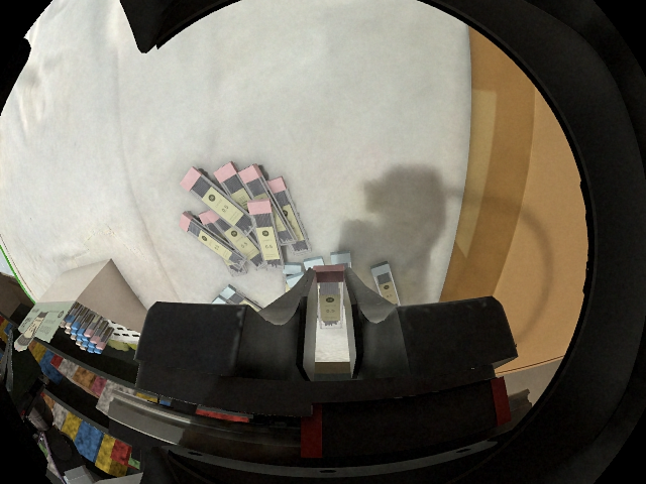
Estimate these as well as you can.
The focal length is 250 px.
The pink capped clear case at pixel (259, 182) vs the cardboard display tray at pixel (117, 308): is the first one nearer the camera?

yes

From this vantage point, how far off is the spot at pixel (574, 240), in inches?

about 4.7 inches

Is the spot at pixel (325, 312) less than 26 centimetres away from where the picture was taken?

yes

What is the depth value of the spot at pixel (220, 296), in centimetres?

about 25.4 centimetres

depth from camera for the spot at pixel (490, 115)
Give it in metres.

about 0.137 metres

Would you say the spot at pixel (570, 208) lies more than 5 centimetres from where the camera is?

yes

